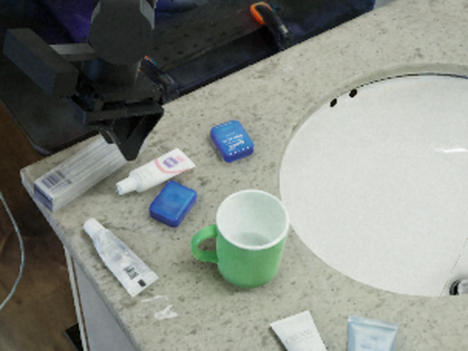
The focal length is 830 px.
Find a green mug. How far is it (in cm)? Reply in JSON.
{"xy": [250, 212], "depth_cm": 91.6}
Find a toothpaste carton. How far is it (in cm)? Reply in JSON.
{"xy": [104, 160], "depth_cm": 97.4}
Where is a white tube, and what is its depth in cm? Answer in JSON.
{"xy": [170, 167], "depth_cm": 100.0}
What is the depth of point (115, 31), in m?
0.744
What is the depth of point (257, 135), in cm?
105.7
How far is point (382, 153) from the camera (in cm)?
120.0
